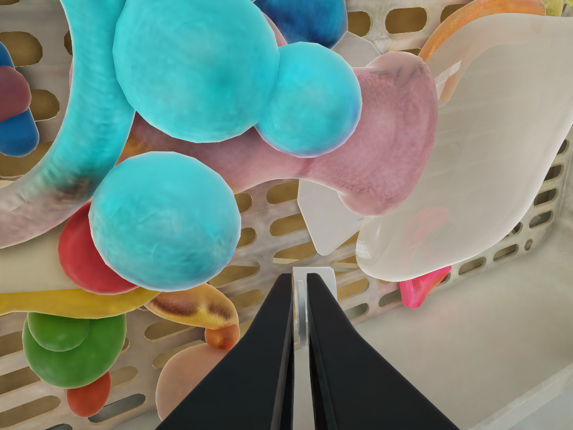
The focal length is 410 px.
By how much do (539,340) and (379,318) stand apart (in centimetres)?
7.5

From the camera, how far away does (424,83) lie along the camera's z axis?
11.6 centimetres

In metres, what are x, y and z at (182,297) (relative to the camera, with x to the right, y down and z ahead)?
(-0.035, 0.028, 0.140)

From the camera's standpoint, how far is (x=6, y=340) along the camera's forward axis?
0.544ft

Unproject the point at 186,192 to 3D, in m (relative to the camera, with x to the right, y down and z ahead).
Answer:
(-0.016, -0.004, 0.068)

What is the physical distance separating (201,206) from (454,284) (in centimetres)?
20.8

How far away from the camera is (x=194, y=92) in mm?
61

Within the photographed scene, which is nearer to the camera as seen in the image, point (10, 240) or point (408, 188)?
point (10, 240)

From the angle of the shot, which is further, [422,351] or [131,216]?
[422,351]

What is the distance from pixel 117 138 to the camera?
7.1 cm

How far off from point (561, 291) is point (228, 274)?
0.605ft

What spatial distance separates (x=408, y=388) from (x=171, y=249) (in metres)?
0.041

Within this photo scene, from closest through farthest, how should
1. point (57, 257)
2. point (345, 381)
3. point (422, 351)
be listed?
1. point (345, 381)
2. point (57, 257)
3. point (422, 351)

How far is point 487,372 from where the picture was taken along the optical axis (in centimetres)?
18.2

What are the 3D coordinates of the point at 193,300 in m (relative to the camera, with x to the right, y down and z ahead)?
(-0.032, 0.030, 0.143)

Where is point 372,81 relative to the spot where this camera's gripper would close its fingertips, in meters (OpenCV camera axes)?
(0.022, -0.060, 0.008)

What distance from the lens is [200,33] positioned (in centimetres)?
5.8

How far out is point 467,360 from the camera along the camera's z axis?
0.189 m

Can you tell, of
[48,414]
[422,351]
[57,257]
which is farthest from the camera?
[422,351]

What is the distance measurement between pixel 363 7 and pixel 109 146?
12.0cm

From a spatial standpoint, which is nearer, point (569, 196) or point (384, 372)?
point (384, 372)

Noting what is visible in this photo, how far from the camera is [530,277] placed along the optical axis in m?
0.243

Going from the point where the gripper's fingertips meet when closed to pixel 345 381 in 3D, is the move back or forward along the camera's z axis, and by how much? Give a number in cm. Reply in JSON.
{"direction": "back", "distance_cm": 5.1}

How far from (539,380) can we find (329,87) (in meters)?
0.175

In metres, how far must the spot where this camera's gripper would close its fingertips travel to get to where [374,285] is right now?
0.106

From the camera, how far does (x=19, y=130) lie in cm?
10.6

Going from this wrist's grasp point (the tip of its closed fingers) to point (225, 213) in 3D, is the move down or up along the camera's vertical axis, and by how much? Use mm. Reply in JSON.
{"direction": "up", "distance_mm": 21}
